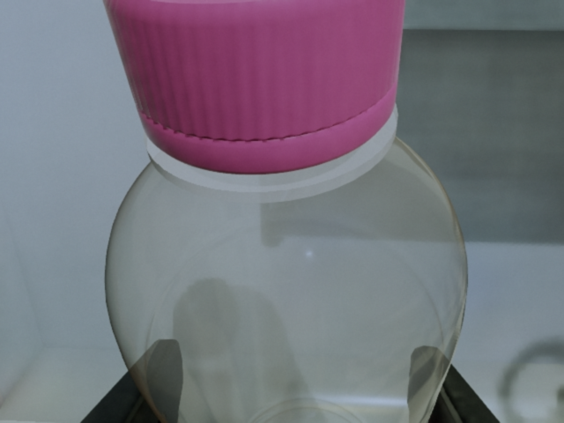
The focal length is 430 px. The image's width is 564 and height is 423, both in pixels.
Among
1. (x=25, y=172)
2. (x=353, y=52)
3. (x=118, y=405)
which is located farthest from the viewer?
(x=25, y=172)

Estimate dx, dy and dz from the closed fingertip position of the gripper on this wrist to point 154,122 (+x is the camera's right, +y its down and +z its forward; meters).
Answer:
(-0.016, -0.043, -0.056)

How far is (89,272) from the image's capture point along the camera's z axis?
0.696 feet

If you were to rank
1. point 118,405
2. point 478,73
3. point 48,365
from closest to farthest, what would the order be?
point 118,405, point 478,73, point 48,365

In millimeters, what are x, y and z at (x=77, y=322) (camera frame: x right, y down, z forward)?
(-107, 58, 226)

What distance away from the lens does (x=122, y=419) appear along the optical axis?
71 millimetres

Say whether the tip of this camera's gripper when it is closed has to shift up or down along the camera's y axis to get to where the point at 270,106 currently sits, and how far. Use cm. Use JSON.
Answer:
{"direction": "up", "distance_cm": 4.3}

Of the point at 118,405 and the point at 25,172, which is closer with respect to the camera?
the point at 118,405

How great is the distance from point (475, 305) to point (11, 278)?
229 millimetres

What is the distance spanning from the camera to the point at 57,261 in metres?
0.210

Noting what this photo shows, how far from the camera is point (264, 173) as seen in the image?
0.140ft

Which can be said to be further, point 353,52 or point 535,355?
point 535,355

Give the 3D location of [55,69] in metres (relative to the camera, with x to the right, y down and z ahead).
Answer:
(-0.090, -0.057, 0.172)

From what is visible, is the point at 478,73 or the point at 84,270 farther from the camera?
the point at 84,270

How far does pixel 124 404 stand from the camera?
0.075 meters

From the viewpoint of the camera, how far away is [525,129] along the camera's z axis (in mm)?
172

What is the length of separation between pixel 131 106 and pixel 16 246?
9.5 cm

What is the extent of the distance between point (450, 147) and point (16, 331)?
0.232m

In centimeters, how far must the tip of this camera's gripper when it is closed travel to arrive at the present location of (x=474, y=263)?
13.2

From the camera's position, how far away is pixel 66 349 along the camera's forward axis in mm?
234

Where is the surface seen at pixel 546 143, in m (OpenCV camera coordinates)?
(0.107, -0.028, 0.174)

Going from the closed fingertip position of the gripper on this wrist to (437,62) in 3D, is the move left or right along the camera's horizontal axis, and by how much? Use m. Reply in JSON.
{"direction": "right", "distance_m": 0.056}

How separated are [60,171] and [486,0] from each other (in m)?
0.174

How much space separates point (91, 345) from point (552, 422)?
24.3 cm

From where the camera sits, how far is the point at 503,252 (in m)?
0.196

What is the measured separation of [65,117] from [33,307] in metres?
0.106

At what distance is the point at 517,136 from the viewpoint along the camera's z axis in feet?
0.569
